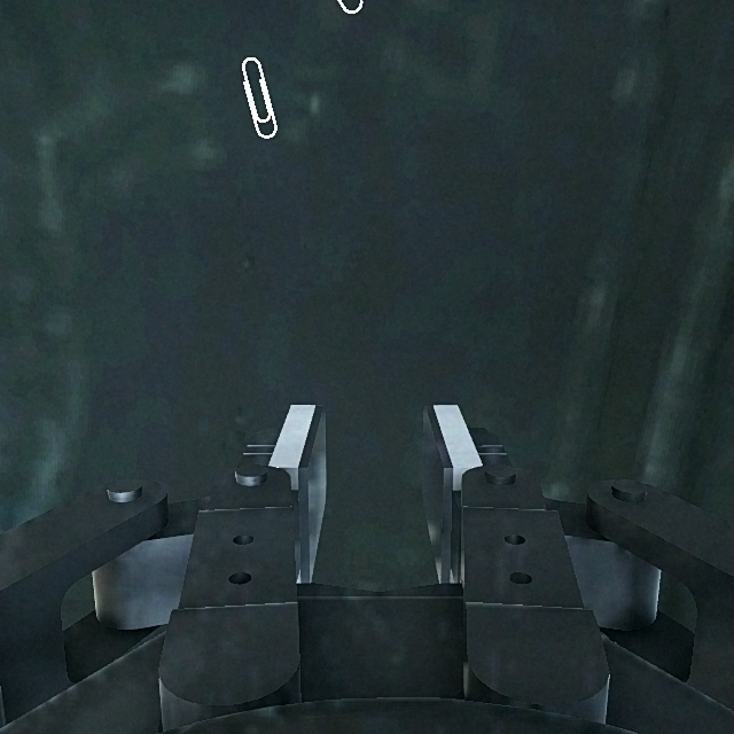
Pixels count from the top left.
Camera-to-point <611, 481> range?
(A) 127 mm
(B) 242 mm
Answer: A
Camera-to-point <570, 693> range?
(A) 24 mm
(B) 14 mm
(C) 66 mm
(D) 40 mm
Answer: C
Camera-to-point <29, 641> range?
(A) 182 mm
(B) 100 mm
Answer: B
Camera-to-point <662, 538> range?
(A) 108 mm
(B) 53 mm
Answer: A
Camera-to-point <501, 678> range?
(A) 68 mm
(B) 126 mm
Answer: A
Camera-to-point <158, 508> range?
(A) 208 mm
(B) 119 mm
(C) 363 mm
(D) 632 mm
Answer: B
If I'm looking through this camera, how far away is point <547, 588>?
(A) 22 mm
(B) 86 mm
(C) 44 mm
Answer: B
